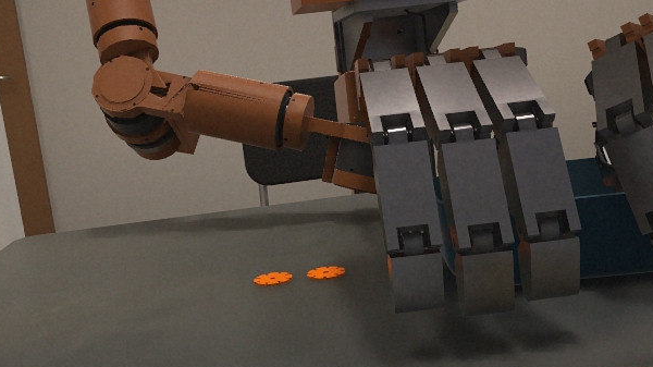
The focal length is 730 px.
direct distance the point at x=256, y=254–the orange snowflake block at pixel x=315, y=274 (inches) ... 4.6
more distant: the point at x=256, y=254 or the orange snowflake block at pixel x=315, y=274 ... point at x=256, y=254
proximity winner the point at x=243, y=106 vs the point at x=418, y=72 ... point at x=418, y=72
